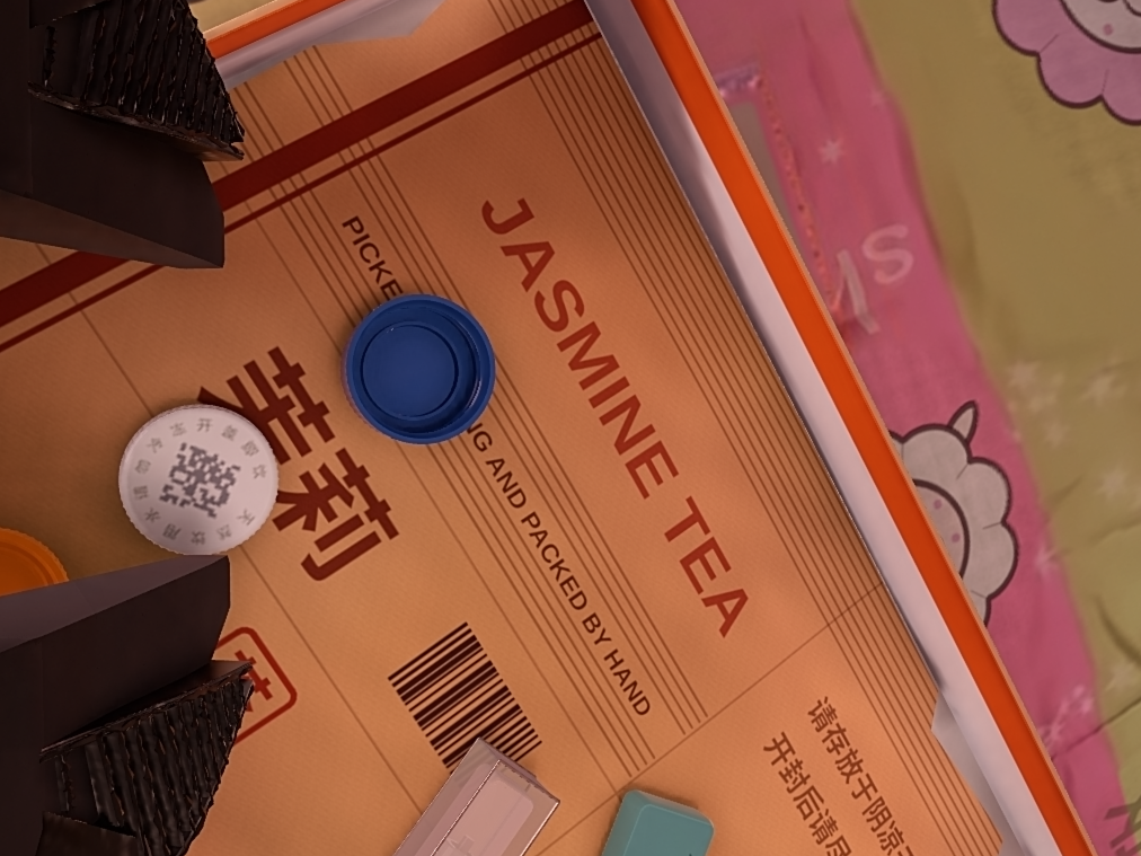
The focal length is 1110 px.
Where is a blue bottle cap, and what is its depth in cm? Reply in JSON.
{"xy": [398, 347], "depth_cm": 24.7}
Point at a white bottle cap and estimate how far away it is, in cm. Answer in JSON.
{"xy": [191, 496], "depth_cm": 22.1}
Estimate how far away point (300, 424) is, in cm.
24.2
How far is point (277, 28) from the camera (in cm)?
22.0
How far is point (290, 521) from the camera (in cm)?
24.1
